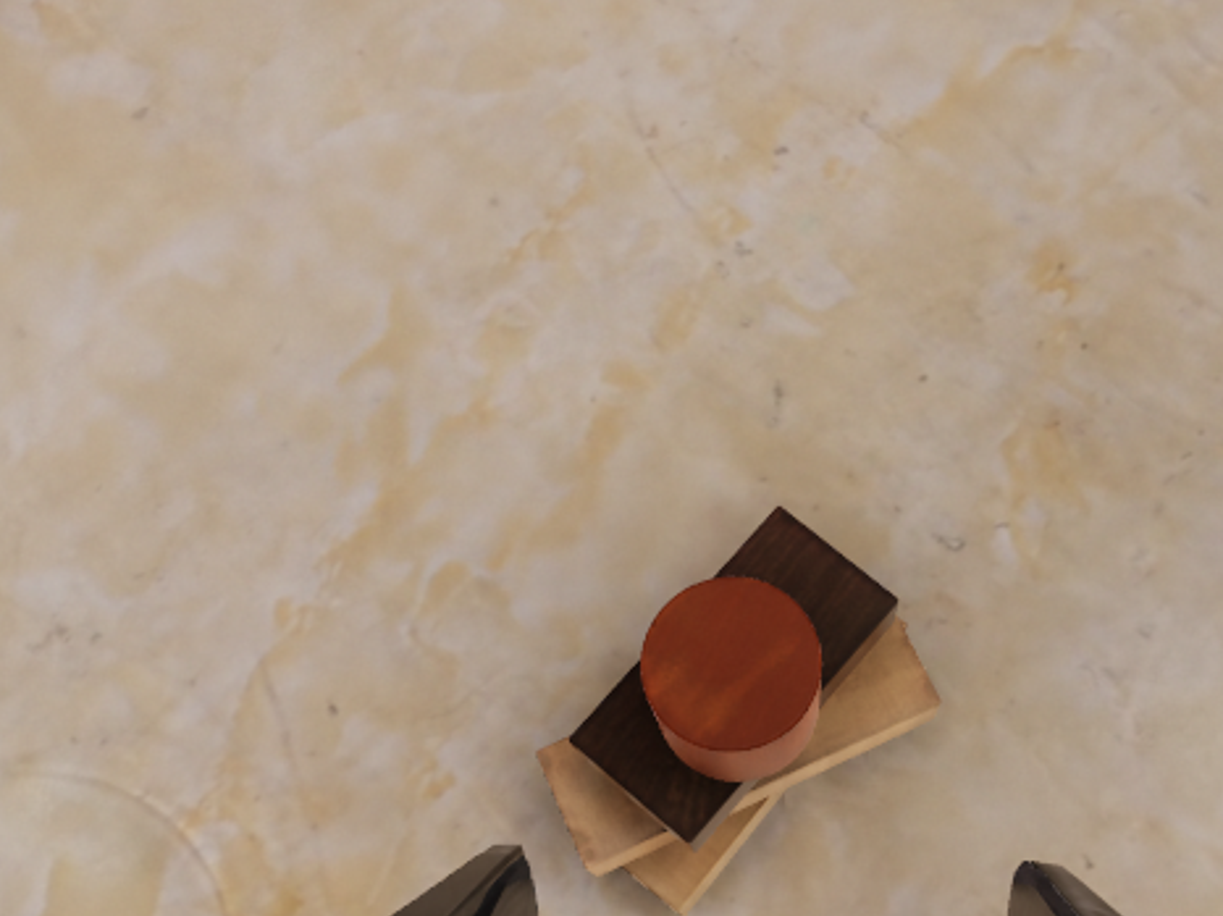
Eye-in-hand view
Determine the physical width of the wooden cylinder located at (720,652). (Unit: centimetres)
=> Just about 3 cm.
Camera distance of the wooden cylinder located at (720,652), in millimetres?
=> It's about 220 mm away.
